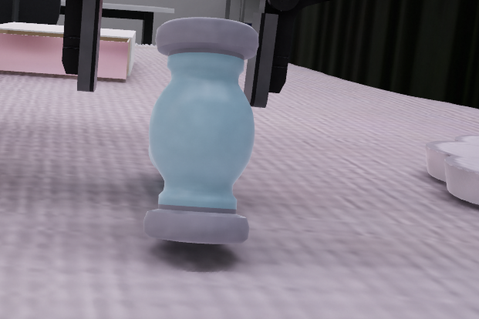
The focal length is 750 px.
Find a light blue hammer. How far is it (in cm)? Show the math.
Pixel: (220, 122)
Endpoints: (195, 242), (208, 17)
Size in pixels = √((208 - 195)² + (242 - 17)²) = 225 px
True size ≈ 6.9 cm
Depth = focal length × true size / size in pixels = 750 × 6.9 / 225 = 23.0 cm
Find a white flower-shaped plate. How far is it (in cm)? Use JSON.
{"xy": [477, 166], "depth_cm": 34.1}
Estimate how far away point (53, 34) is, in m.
0.884
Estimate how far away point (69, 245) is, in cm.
24.3
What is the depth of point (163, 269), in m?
0.228
